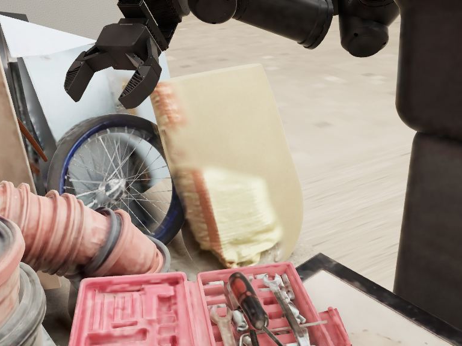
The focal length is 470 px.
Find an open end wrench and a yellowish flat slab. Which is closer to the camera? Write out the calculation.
Open end wrench: pixel (226, 322), depth: about 50.2 cm
Yellowish flat slab: pixel (210, 120), depth: about 150.1 cm
Depths: 50.2 < 150.1
Answer: open end wrench
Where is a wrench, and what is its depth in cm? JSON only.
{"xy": [277, 291], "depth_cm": 53.9}
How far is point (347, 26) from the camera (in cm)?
75.8
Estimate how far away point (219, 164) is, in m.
1.48
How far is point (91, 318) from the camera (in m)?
0.52
